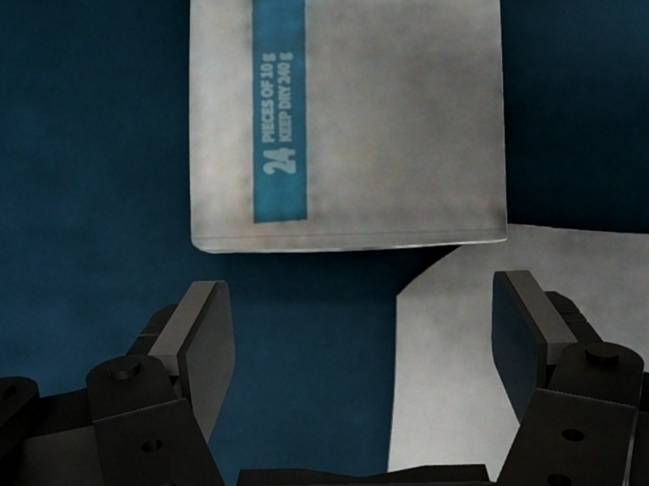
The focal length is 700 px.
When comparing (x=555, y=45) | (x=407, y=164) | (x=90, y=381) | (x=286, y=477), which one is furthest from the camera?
(x=555, y=45)

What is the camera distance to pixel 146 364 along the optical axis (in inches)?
4.44

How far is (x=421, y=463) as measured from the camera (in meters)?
0.24

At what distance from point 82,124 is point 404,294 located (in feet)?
0.43

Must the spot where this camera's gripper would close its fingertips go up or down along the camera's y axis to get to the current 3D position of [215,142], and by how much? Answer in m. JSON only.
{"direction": "up", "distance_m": 0.048}

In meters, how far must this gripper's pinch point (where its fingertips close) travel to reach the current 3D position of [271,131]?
0.09

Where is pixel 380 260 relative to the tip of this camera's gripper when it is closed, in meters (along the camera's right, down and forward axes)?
(0.012, -0.011, 0.094)

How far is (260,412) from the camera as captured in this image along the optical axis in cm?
24.6

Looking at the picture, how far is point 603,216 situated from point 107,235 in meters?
0.18

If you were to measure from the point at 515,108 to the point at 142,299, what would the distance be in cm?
15.0

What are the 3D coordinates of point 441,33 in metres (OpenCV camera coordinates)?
(0.036, -0.065, 0.214)

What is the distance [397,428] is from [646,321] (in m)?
0.09

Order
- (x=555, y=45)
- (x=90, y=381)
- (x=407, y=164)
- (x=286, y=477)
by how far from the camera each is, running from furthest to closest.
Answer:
(x=555, y=45)
(x=407, y=164)
(x=90, y=381)
(x=286, y=477)

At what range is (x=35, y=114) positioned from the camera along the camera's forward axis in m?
0.26

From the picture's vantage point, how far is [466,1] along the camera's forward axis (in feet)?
0.70

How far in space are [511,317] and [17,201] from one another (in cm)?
19.4

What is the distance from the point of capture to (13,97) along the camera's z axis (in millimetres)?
258

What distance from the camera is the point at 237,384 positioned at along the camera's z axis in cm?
24.7

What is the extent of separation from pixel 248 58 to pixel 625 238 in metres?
0.14

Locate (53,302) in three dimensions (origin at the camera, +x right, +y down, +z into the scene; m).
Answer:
(-0.098, 0.022, 0.253)

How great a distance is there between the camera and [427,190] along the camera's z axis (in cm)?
21.2

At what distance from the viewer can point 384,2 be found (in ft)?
0.71

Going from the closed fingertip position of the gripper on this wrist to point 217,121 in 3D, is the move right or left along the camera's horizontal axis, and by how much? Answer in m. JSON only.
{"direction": "left", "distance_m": 0.041}

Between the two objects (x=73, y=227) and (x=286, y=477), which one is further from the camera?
(x=73, y=227)

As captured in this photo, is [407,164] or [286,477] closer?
[286,477]

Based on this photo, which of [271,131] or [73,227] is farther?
[73,227]

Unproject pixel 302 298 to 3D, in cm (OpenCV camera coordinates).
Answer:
(-0.8, 2.0, 24.8)
